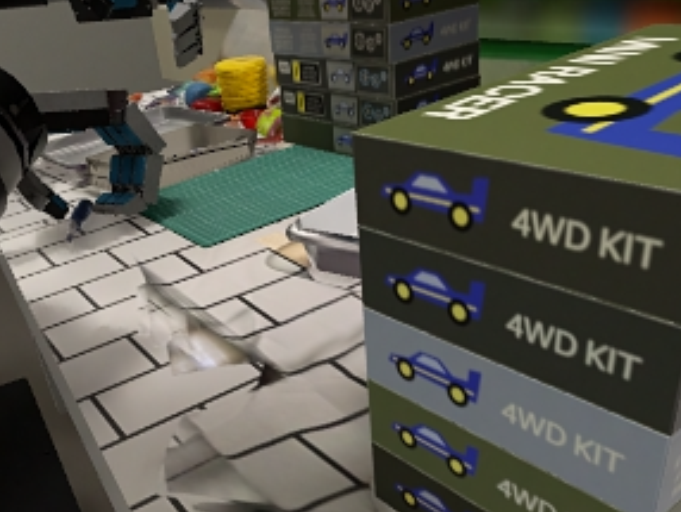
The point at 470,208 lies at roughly 10.7 in from the camera.
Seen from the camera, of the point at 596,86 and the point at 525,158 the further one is the point at 596,86.
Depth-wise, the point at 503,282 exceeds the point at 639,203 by 1.8 in.
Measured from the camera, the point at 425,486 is 13.8 in away.
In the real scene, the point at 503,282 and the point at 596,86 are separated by 4.3 in, point to point.
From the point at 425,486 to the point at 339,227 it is 15.4 in.
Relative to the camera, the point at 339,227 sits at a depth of 28.0 in.
